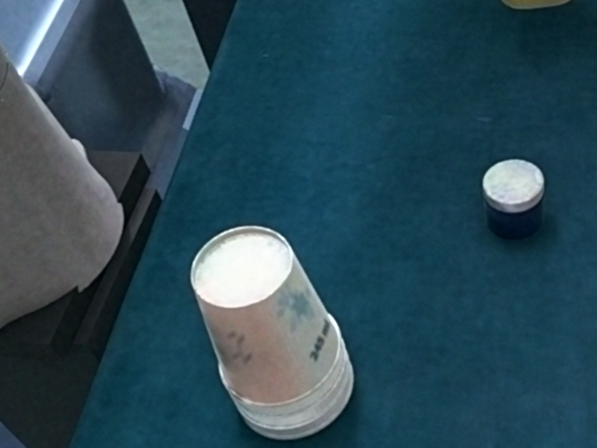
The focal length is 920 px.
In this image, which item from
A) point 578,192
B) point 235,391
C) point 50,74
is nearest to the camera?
point 235,391

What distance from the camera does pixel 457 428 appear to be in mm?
521

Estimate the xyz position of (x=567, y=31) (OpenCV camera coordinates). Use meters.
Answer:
(0.211, -0.151, 0.724)

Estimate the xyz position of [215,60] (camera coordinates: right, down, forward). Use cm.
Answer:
(-6.7, -13.4, 79.4)

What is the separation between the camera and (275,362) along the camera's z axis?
19.28 inches

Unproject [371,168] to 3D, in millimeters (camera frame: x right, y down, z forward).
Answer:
(53, -40, 672)

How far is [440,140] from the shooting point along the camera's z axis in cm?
67.6

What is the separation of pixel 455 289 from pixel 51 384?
12.14 inches

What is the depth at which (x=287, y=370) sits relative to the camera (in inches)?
19.52

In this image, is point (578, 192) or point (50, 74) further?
point (50, 74)

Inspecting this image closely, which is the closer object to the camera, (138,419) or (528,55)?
(138,419)

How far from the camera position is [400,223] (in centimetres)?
63.2

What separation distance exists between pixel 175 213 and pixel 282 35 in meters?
0.201

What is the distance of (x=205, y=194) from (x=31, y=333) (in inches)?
6.29

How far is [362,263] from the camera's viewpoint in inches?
24.27

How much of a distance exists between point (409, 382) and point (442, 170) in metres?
0.175

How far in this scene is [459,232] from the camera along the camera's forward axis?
61.5 centimetres

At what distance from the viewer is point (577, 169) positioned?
629mm

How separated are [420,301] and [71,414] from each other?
11.98 inches

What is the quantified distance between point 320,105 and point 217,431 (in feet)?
0.929

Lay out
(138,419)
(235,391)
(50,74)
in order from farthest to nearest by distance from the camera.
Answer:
1. (50,74)
2. (138,419)
3. (235,391)

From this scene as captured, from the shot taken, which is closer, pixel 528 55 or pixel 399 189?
pixel 399 189

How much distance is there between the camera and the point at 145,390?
58.8 cm
